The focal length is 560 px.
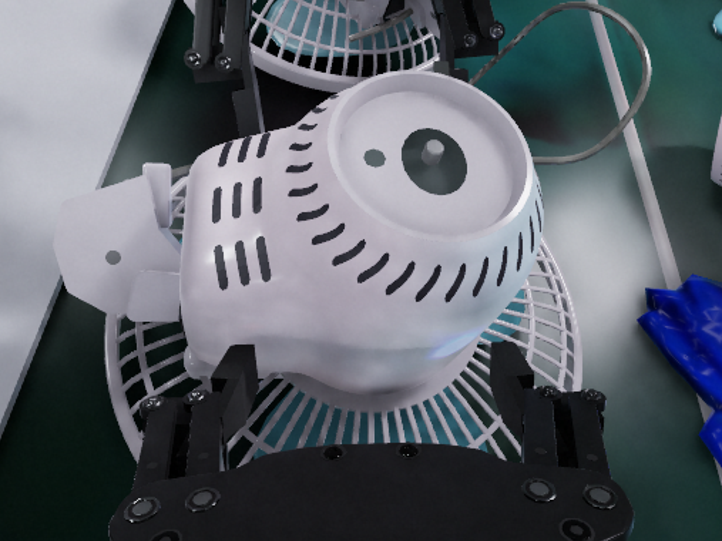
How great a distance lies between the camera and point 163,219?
0.200 meters

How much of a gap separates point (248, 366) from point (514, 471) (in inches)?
3.26

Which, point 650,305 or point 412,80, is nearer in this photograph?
point 412,80

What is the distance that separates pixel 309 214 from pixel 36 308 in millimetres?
169

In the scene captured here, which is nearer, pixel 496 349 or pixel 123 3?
pixel 496 349

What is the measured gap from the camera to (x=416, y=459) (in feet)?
0.362

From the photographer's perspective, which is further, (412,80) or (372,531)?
(412,80)

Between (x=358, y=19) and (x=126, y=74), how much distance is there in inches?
5.47

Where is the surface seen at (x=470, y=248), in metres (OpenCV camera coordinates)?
(0.028, -0.006, 0.139)

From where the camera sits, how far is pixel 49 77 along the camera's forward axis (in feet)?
1.002

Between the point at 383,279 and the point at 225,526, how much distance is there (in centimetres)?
6.8

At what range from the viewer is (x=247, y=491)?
10.4 centimetres

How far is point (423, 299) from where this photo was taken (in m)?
0.145

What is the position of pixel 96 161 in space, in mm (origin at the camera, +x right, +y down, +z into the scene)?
(-136, -56, 288)

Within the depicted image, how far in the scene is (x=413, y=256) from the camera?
13.9cm

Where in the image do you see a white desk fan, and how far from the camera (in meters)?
[372, 348], 0.166 meters

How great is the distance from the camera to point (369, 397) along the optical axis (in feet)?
0.705

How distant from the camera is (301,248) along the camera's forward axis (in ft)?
0.492
